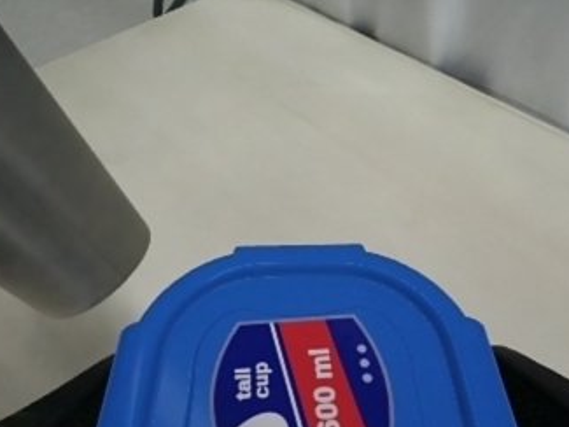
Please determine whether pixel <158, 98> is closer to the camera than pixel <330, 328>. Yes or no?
no

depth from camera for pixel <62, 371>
Its depth is about 29.8 cm.

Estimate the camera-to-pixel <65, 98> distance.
I'd say 51.5 cm.

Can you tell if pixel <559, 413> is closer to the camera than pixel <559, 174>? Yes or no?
yes

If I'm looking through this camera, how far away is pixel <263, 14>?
Roughly 62.8 cm from the viewpoint.

